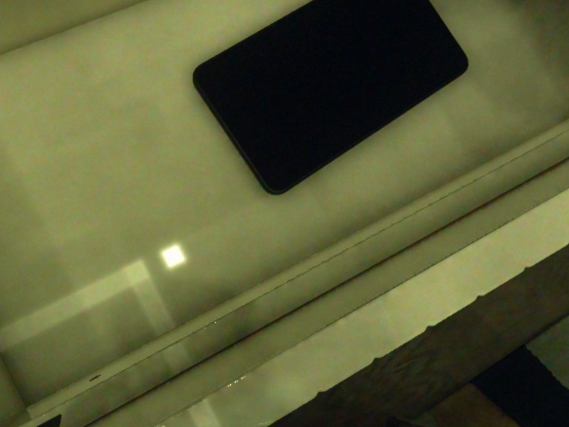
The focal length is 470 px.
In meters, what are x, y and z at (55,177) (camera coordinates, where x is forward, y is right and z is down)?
(0.249, -0.122, -0.019)

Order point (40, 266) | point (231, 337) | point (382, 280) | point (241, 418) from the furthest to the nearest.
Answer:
point (40, 266)
point (231, 337)
point (382, 280)
point (241, 418)

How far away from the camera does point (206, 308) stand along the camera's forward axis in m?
0.256

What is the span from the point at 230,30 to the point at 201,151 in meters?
0.075

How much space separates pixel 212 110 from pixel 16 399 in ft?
0.585

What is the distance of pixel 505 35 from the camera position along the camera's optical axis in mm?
321

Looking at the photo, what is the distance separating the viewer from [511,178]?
235 mm

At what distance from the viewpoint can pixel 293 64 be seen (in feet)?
0.912

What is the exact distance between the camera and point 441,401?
605mm

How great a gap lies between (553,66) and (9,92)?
1.102ft

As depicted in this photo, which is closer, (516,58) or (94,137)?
(94,137)

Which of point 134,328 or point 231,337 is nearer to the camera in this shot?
point 231,337

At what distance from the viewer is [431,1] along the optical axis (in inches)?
12.31

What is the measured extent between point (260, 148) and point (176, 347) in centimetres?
12.3

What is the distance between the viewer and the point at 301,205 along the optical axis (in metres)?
0.276

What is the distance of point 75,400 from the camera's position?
0.180 m

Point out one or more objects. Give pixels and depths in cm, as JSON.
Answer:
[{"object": "black smartphone", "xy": [394, 43], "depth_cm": 29.4}]

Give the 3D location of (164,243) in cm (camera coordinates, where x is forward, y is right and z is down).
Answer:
(25.6, -6.6, 1.7)
